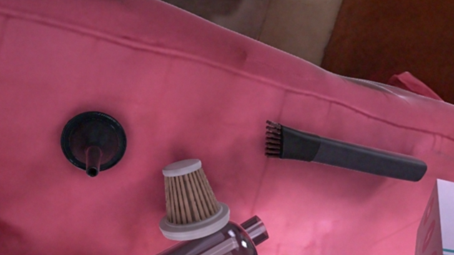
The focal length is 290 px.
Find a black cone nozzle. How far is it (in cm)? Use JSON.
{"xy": [85, 133], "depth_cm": 17.4}
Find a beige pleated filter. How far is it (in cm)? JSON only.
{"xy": [188, 188], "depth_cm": 18.5}
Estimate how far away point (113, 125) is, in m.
0.187
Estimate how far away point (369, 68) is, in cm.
64.3
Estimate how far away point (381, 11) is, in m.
0.631
